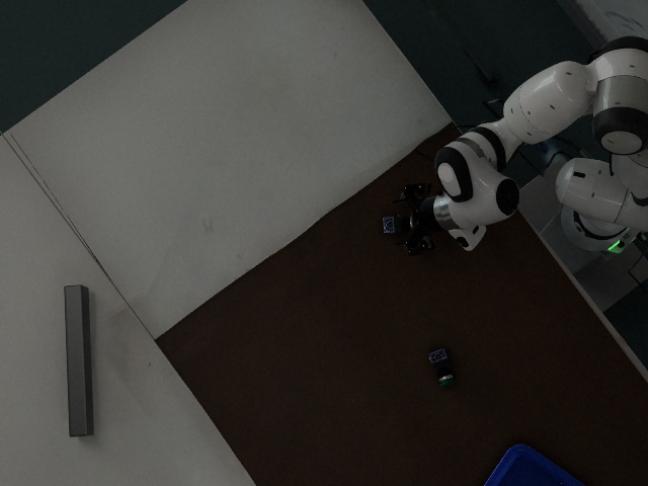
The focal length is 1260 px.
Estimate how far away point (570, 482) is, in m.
2.601
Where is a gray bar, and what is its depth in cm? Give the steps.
Pixel: (74, 377)
Edge pixels: (76, 284), (81, 436)
Apparent size = √((81 − 76)² + (436 − 284)²) = 152 px
Physical size ≈ 32.0 cm
Distance = focal length × physical size ÷ apparent size = 1260 × 32.0 ÷ 152 = 265.3 cm
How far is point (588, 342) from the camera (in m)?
2.661
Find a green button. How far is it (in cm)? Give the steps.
Pixel: (440, 359)
Edge pixels: (434, 350), (448, 385)
Apparent size = √((448 − 434)² + (385 − 350)²) = 38 px
Physical size ≈ 8.0 cm
Distance = focal length × physical size ÷ apparent size = 1260 × 8.0 ÷ 38 = 265.3 cm
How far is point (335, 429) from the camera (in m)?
2.666
